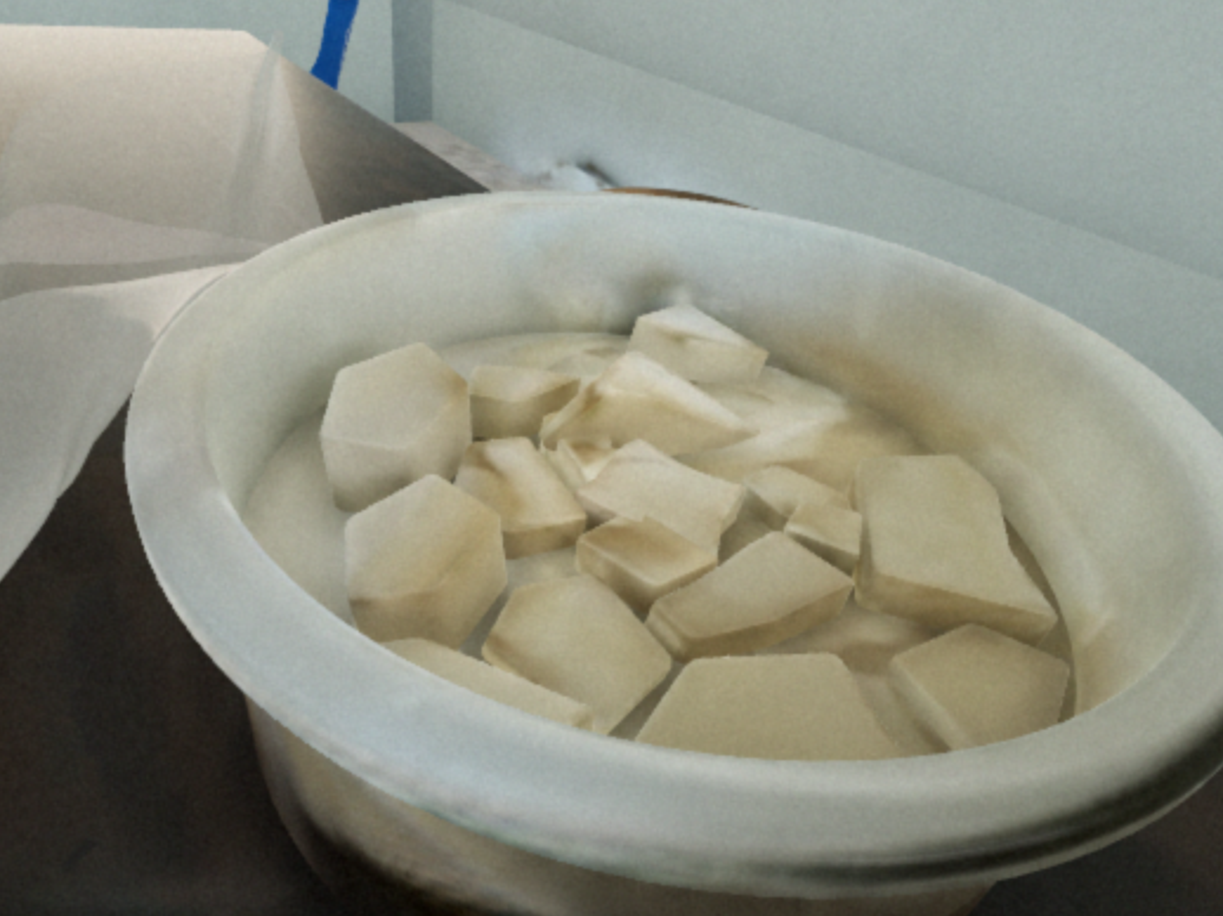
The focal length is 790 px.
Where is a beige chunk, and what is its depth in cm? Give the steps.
Position in the image: (759, 581)
Endpoints: (725, 563), (773, 644)
Size in the image = √((773 - 725)² + (644 - 563)²) = 94 px
Physical size ≈ 2.0 cm
Depth = focal length · physical size / size in the image = 790 · 2.0 / 94 = 16.8 cm
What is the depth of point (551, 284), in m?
0.27
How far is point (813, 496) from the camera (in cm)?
20.8
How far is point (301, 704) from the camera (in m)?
0.10
